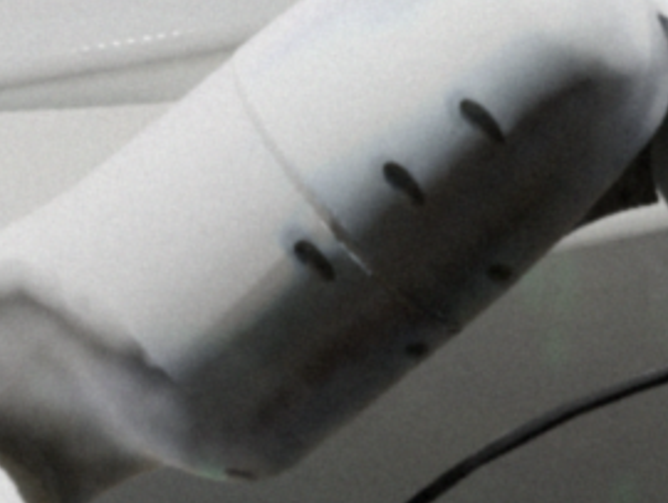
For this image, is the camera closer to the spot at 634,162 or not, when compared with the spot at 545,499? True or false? true
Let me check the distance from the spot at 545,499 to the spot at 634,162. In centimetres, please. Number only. 90.2
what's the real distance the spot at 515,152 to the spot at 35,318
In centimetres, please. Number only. 15.7
